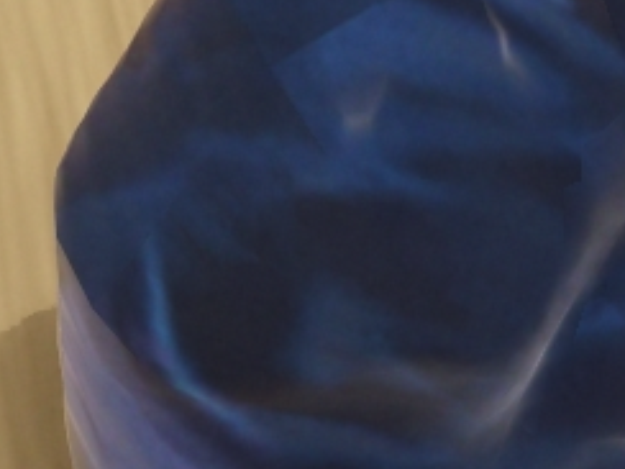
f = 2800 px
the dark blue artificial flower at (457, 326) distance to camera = 25.7 centimetres.
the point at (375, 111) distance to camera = 25.5 centimetres.
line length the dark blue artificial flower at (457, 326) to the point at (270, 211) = 2.0 centimetres.
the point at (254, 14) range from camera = 26.1 centimetres.
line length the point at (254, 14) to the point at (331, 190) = 1.9 centimetres.
